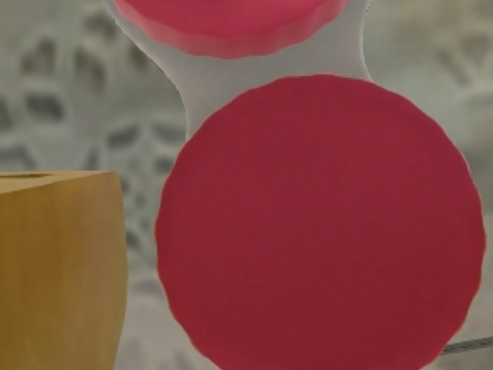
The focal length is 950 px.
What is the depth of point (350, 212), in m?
0.08
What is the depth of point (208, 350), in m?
0.08
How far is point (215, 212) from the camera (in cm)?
7.9
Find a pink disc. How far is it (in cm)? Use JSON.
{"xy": [362, 235], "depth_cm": 7.8}
